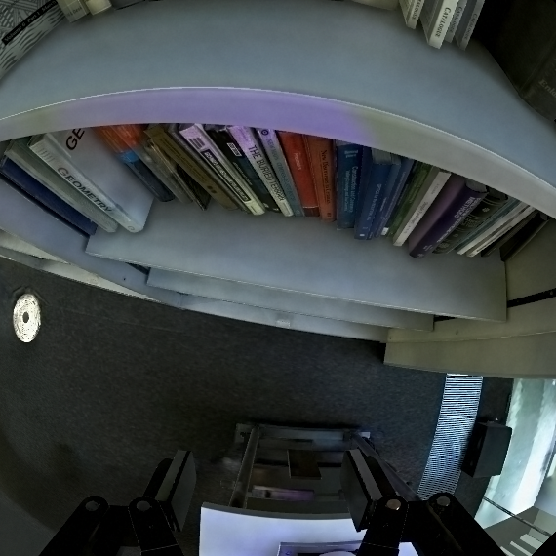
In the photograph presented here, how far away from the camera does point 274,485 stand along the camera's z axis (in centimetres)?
84.8

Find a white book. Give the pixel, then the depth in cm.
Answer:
(77, 153), 27.0 cm

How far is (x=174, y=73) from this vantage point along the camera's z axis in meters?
0.090

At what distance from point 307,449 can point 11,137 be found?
1290mm

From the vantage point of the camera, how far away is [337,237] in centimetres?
49.5

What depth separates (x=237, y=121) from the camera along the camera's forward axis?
0.353ft

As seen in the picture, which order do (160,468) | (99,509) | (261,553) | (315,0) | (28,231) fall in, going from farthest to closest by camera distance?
(261,553), (28,231), (315,0), (160,468), (99,509)

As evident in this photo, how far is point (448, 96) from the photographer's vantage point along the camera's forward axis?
0.312ft

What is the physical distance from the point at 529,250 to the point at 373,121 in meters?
0.613

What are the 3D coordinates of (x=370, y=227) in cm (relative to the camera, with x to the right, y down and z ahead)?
(16.0, -8.5, 44.5)

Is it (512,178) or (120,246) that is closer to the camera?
(512,178)

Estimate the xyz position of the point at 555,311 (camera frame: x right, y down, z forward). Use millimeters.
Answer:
(538, 72, 326)

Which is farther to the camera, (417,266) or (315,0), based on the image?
(417,266)

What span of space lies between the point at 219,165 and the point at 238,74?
0.277 metres

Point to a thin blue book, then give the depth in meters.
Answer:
[386, 194], 0.335 meters

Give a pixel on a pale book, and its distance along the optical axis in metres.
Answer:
(85, 206), 0.374 metres

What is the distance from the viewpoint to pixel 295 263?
1.576ft

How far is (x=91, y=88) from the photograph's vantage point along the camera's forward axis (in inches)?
3.51

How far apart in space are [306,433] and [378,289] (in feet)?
2.933

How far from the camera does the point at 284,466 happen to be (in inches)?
34.25
